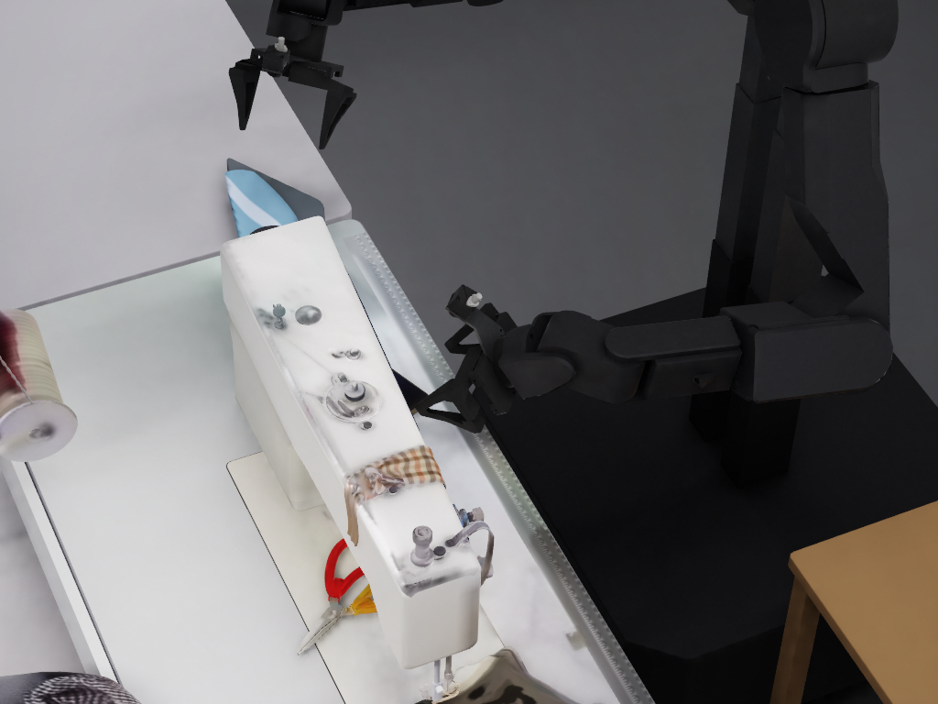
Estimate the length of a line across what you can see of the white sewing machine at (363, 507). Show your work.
Actual size ≈ 54.2 cm
Endpoints: (230, 240), (457, 695)
Size in the image = √((457 - 230)² + (695 - 240)²) = 508 px
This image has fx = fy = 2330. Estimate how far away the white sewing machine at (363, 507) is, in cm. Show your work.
Distance = focal length · actual size / size in the image = 2330 · 54.2 / 508 = 248.6 cm
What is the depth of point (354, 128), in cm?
414.1
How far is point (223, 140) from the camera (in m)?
2.971
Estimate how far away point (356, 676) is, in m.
2.388
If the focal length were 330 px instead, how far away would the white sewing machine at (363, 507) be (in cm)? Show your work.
Distance = focal length · actual size / size in the image = 330 · 54.2 / 508 = 35.2 cm
